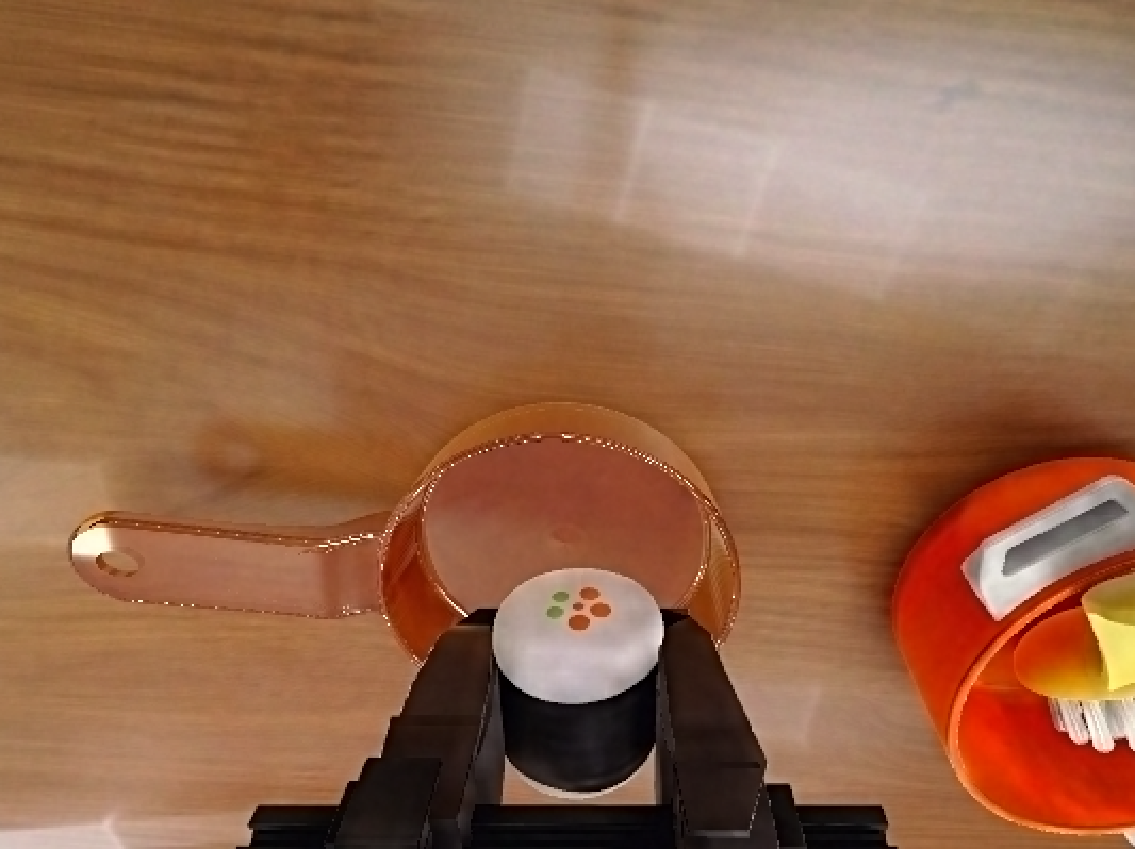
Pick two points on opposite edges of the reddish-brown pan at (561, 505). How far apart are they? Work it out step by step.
Physical size: about 14.8 cm
Edges: (68, 558), (725, 521)
Size in pixels = sqrt((725 - 68)^2 + (558 - 521)^2) = 658 px
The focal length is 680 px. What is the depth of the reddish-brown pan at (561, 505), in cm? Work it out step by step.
Depth = focal length * physical size / size in pixels = 680 * 14.8 / 658 = 15.3 cm
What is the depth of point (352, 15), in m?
0.125
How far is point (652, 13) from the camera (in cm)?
12.5
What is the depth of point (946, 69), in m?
0.129
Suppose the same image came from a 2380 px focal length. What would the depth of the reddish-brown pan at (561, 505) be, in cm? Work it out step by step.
Depth = focal length * physical size / size in pixels = 2380 * 14.8 / 658 = 53.5 cm
